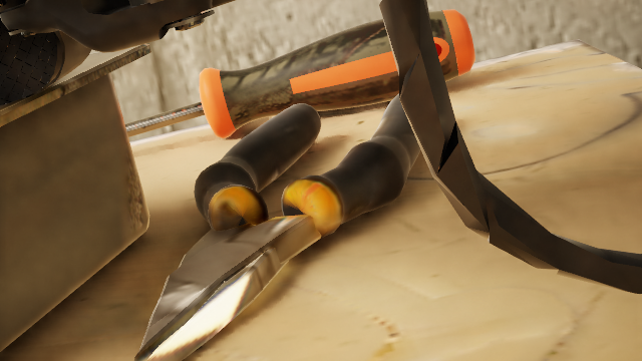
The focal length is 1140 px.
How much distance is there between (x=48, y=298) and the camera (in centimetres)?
23.9

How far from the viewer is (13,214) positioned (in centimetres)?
23.1

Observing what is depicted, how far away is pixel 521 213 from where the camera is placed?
158 millimetres

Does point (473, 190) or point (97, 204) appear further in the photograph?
point (97, 204)

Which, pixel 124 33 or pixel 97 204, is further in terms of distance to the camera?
pixel 97 204

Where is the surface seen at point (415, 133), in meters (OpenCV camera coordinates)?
(0.012, -0.006, 0.149)

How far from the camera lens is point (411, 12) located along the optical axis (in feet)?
0.458

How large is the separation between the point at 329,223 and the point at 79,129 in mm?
61

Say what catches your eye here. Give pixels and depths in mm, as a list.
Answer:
- black handled pliers (246,269): 224 mm

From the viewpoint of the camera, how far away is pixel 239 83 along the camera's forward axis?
36.9 centimetres

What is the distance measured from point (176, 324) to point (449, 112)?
0.264 ft

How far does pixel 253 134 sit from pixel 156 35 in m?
0.122

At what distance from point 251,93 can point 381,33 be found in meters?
0.046

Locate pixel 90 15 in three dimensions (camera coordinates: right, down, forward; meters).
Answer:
(-0.037, -0.027, 0.184)

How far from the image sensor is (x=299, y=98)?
0.368 m

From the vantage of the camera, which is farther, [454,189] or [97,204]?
[97,204]

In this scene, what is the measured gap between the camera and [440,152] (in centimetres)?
14.9

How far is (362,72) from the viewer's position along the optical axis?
1.190 feet
